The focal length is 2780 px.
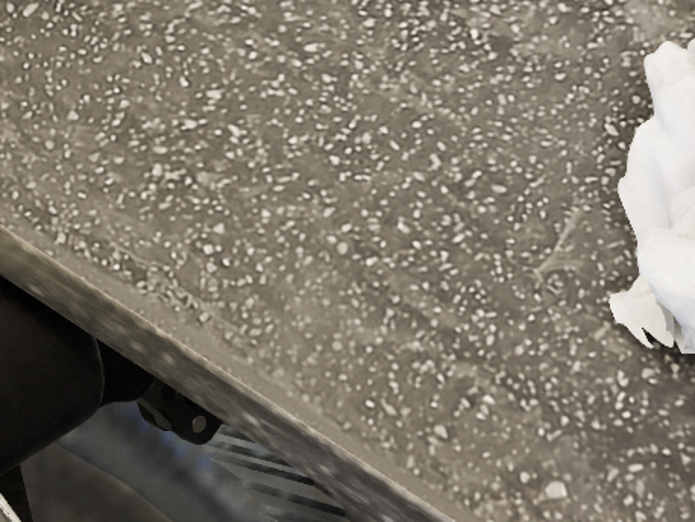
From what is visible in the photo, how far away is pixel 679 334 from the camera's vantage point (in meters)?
0.742

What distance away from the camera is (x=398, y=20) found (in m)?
0.783

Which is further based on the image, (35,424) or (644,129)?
(35,424)

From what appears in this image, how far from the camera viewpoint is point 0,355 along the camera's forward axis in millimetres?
805

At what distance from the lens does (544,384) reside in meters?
0.745

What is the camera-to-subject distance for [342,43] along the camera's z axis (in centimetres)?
77.9

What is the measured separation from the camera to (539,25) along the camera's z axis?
78.7cm

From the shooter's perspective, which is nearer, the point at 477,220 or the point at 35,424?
the point at 477,220

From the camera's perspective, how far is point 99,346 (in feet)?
2.808

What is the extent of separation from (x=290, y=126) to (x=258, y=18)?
34 millimetres

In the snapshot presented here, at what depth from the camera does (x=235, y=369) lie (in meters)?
0.738

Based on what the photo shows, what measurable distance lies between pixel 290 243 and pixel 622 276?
0.299 ft

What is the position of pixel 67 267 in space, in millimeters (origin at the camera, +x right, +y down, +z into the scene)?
(-75, 2, 745)

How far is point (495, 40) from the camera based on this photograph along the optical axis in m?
0.783

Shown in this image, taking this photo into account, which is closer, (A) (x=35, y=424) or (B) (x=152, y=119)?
(B) (x=152, y=119)

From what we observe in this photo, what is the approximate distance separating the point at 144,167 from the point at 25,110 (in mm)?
37

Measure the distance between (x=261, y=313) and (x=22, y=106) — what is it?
8.9 centimetres

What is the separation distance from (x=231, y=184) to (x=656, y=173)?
0.380ft

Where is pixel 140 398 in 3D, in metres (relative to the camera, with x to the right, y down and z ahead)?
(-0.066, 0.044, 0.881)

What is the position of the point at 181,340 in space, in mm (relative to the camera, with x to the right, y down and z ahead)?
(-44, 21, 740)
